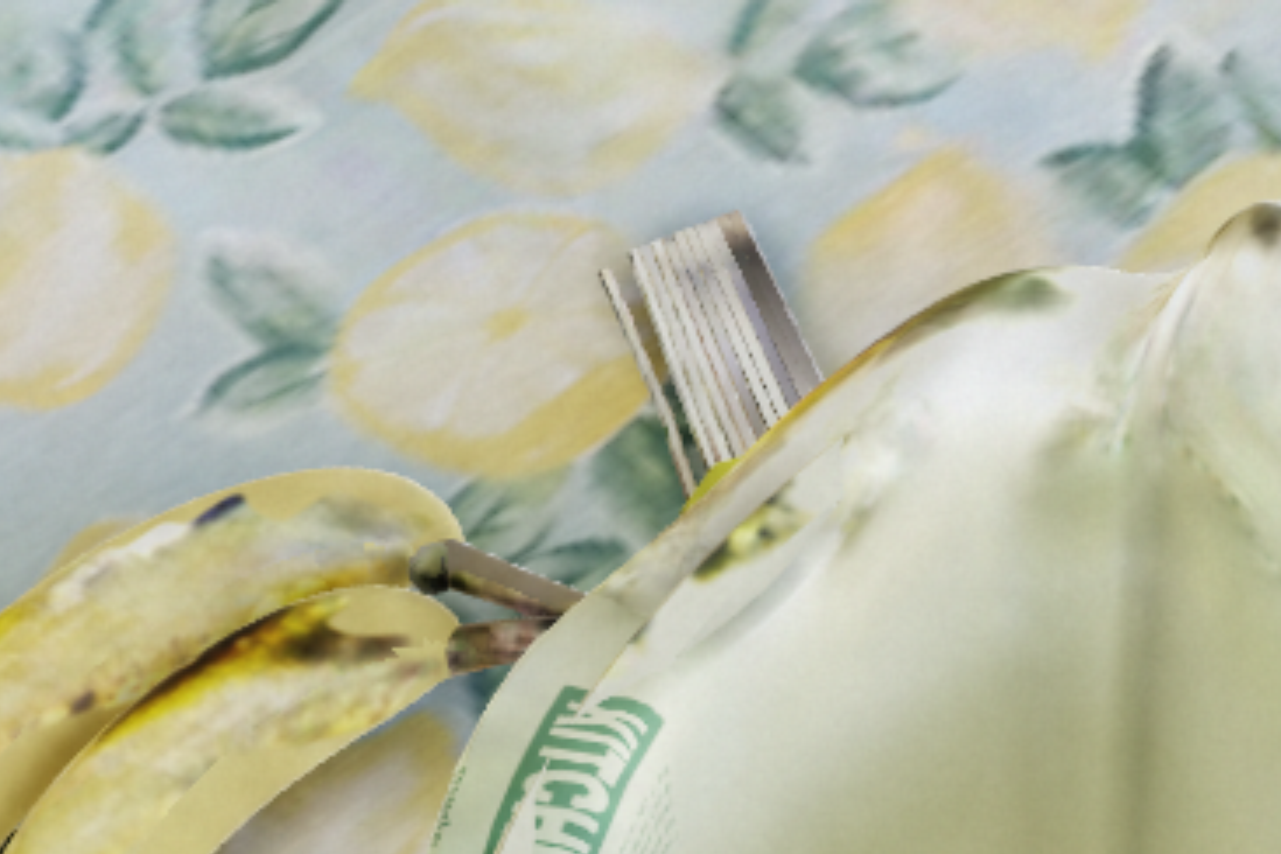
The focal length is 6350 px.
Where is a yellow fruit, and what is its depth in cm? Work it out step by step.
Position in the image: (166, 687)
Endpoints: (18, 598), (237, 829)
Size in pixels = sqrt((237 - 18)**2 + (829 - 598)**2) = 318 px
Real size ~ 7.1 cm
Depth = focal length * real size / size in pixels = 6350 * 7.1 / 318 = 141.8 cm
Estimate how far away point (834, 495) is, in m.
1.18
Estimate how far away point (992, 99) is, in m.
1.50
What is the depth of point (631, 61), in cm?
150.9
